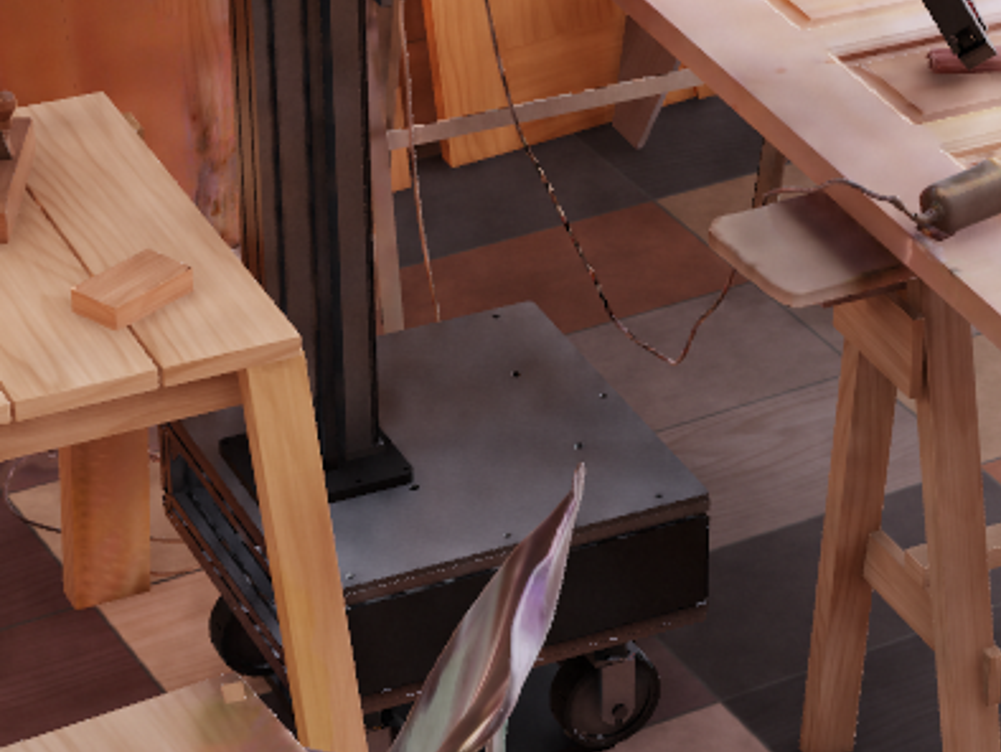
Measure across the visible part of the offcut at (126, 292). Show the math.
True size ~ 12.9 cm
Endpoints: (81, 315), (183, 264)
Apparent size = sqrt((183 - 81)**2 + (315 - 264)**2) = 114 px
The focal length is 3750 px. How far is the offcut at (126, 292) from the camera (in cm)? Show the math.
Depth = focal length * true size / apparent size = 3750 * 12.9 / 114 = 424.3 cm
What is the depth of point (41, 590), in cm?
501.3
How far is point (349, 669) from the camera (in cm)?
426.5
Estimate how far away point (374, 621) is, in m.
4.349
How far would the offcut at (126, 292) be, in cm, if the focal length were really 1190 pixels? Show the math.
Depth = focal length * true size / apparent size = 1190 * 12.9 / 114 = 134.7 cm
